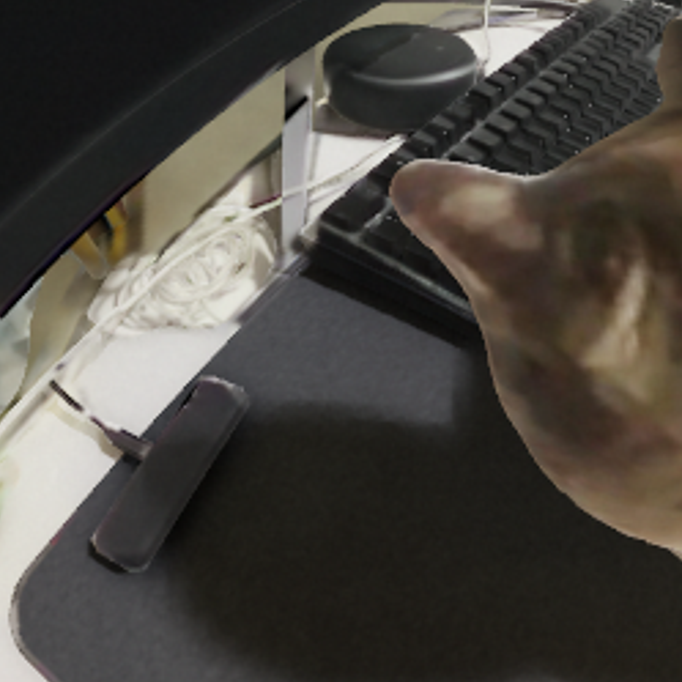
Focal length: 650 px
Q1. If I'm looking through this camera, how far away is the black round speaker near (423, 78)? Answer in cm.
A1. It's about 37.4 centimetres away.

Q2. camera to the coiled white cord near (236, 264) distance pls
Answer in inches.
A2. Estimated at 12.3 inches.

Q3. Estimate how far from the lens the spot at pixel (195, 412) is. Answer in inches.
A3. Approximately 10.3 inches.

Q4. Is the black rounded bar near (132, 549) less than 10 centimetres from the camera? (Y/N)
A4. N.

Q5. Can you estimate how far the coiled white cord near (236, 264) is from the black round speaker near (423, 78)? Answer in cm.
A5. My estimate is 16.9 centimetres.

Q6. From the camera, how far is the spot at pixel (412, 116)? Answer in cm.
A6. Approximately 39.0 centimetres.

